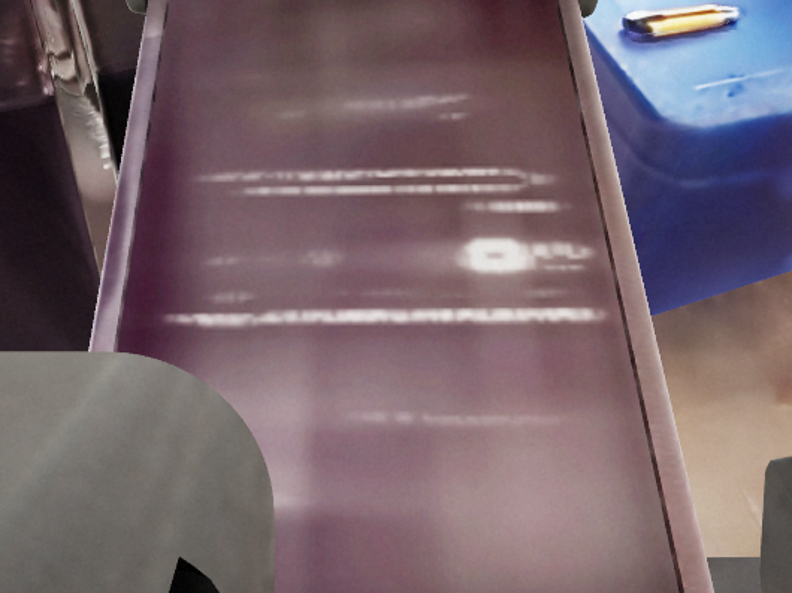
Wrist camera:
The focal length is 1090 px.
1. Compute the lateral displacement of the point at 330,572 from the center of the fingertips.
0.4cm right
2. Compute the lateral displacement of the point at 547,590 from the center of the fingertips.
3.0cm right
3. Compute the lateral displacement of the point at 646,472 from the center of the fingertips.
4.5cm right
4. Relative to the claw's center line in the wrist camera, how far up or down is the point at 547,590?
1.3cm down
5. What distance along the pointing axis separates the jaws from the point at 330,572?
1.6cm
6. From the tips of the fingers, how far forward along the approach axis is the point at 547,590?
1.3cm
